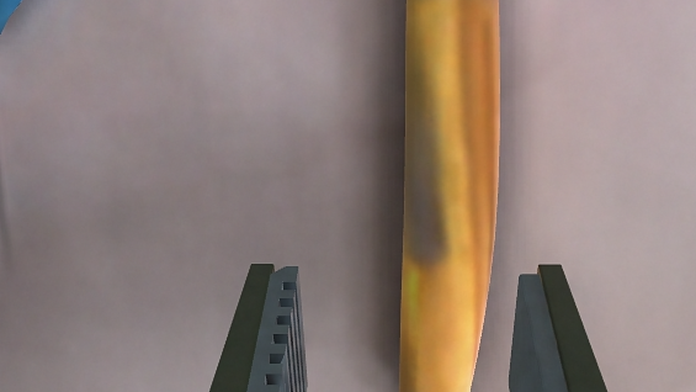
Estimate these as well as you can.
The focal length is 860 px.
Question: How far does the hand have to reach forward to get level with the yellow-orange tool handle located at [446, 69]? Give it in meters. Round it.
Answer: 0.03 meters

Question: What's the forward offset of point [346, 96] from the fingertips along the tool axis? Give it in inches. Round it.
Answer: 2 inches

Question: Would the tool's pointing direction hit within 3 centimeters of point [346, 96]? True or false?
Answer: true

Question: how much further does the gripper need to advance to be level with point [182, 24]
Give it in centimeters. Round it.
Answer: 6 centimeters

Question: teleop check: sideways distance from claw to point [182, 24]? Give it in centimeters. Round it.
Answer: left by 4 centimeters

